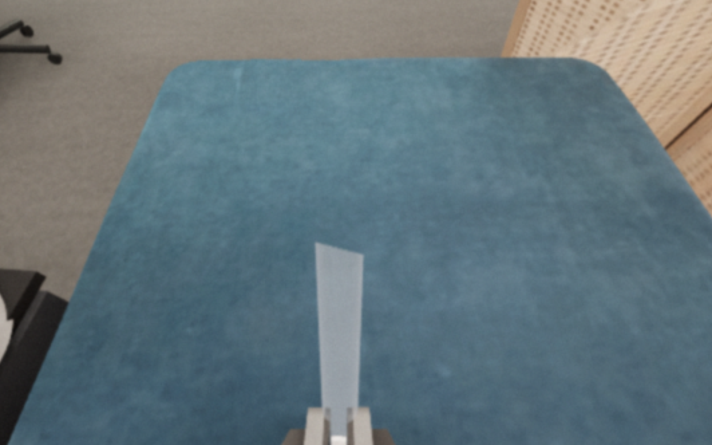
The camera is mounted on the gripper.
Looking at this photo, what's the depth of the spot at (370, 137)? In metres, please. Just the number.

0.475

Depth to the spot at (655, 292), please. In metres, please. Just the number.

0.366

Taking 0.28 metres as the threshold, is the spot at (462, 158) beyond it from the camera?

Yes.

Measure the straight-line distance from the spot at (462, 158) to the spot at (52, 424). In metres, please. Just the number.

0.500

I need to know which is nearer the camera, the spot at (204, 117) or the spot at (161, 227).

spot at (161, 227)

